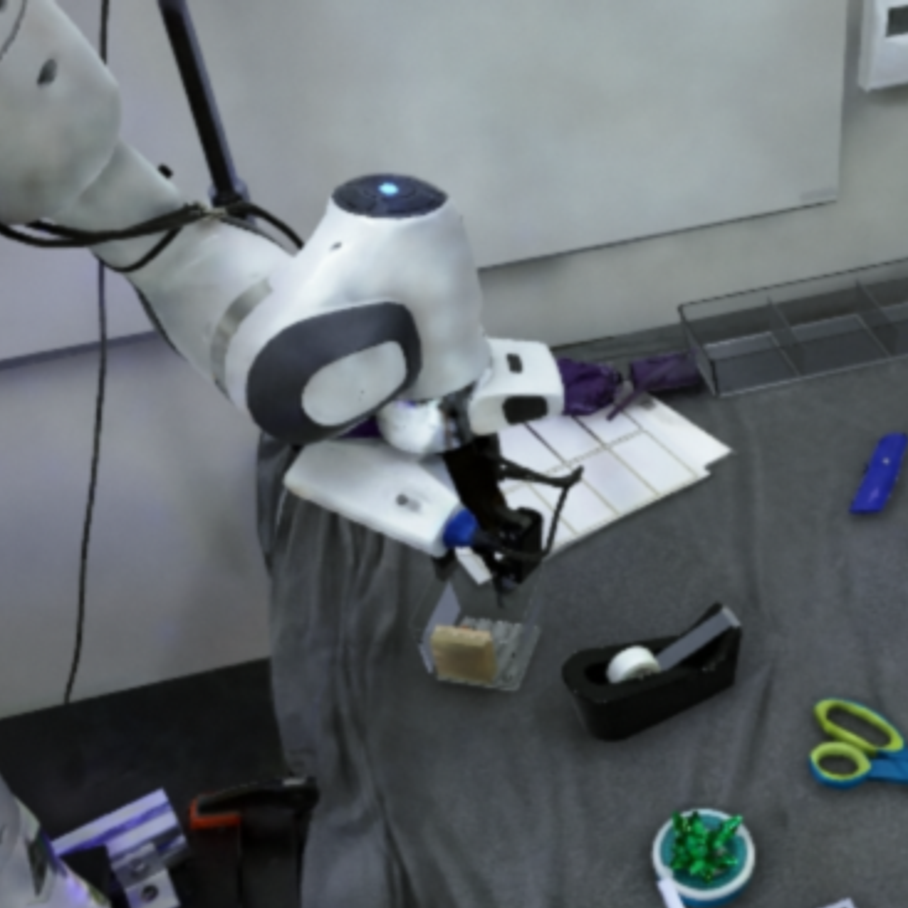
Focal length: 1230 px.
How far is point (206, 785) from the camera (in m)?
1.043
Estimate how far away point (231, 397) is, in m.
0.739
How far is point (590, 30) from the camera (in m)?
1.285
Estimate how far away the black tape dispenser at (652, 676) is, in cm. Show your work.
Real span ≈ 15.0 cm
Opposite edges: (574, 705), (739, 646)
Span in pixels = √((739 - 574)² + (705 - 646)²) = 175 px
Depth = focal length · real span / span in pixels = 1230 · 15.0 / 175 = 105.4 cm
